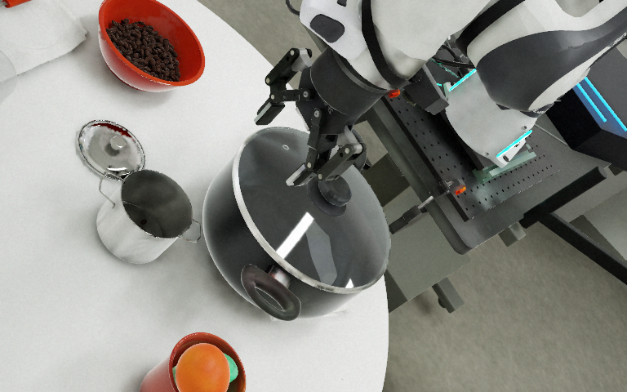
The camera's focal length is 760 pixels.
- How far back from the lens is the red bowl near x=158, y=20 in mm? Tell me briefly.
- About 1103 mm from the camera.
- Check if the small steel pot near x=166, y=198 is closer to camera than point x=482, y=207.
- Yep
- How far is the coffee bean near x=147, y=56 from me, looking through this camera in mm? Tell me briefly.
- 1059 mm or so.
- depth from camera for point x=128, y=57
Answer in mm. Tell me briefly.
- 1031 mm.
- Guess how far point x=129, y=43 is from the lens. Answer in mm. Tell me briefly.
- Looks like 1056 mm.
